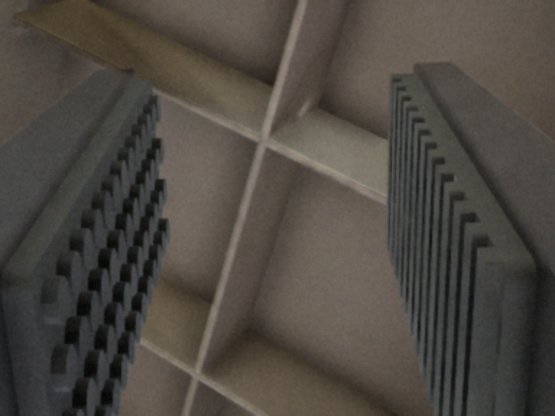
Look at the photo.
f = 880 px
- Point (130,67) is how far from the camera?
- Close to 224 millimetres.
- Point (130,67) from point (142,386), distance?
- Just about 125 millimetres.
- Estimate, in the real 3D scene, the distance from point (58,32) to point (497,399).
- Around 196 millimetres.
- depth check: point (247,6) vs point (142,386), which is farther
- That's point (142,386).
- How far do you reckon point (362,146) is from point (247,6)?
- I get 49 millimetres.
